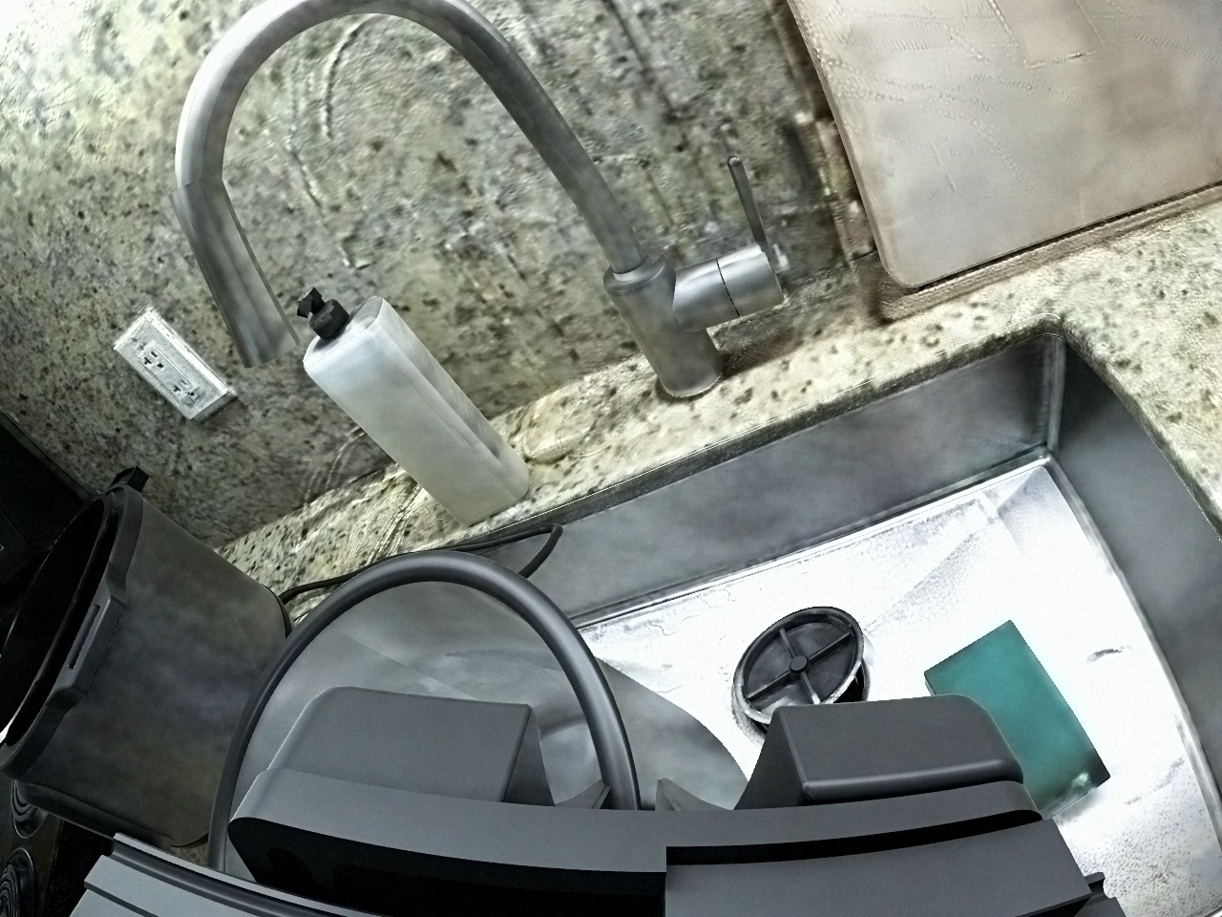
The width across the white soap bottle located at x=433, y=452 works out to 66mm.
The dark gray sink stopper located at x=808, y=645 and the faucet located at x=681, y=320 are 251mm apart.
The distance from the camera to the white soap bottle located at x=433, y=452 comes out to 417mm.
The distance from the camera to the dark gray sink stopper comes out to 440mm.
